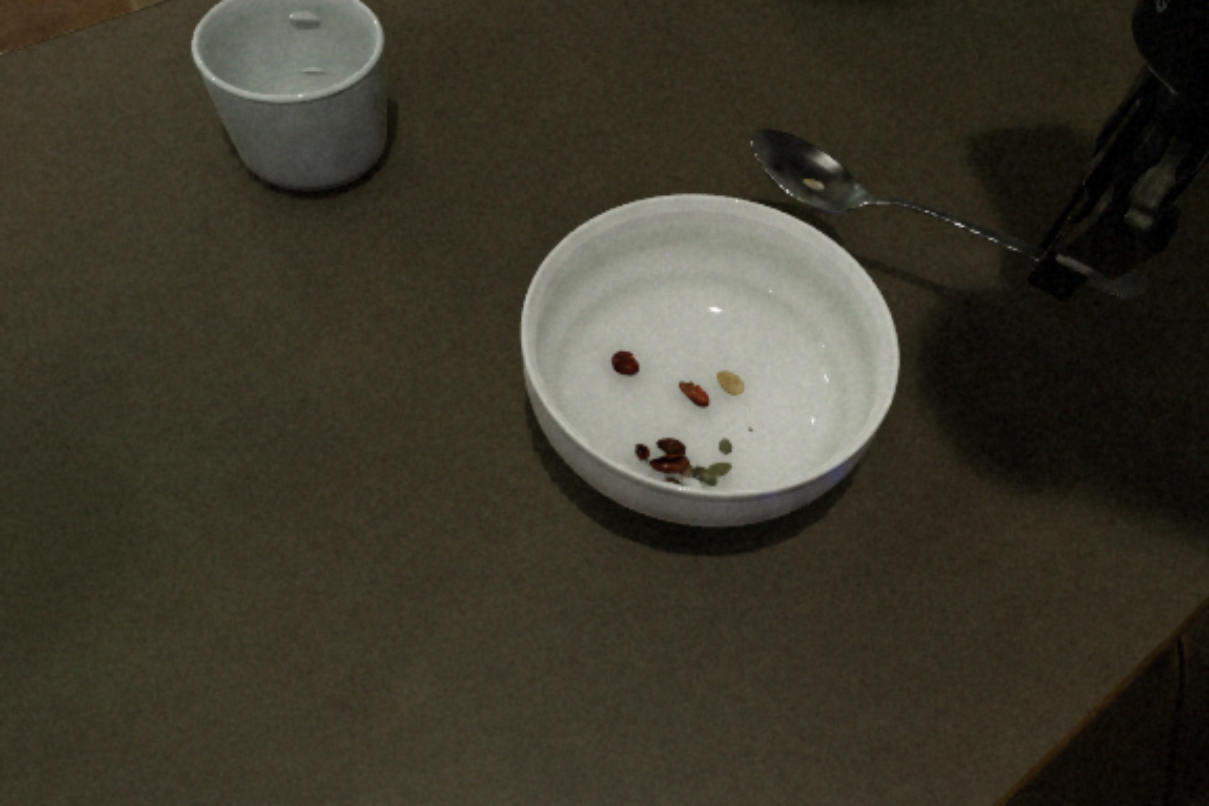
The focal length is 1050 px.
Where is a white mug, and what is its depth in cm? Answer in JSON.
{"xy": [318, 85], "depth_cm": 58.6}
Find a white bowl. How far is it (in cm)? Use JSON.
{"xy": [718, 274], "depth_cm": 51.8}
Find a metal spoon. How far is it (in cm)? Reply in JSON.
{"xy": [839, 194], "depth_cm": 52.4}
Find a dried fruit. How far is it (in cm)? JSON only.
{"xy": [673, 457], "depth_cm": 46.7}
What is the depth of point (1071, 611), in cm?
46.9
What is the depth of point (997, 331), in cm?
55.6
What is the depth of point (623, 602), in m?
0.450
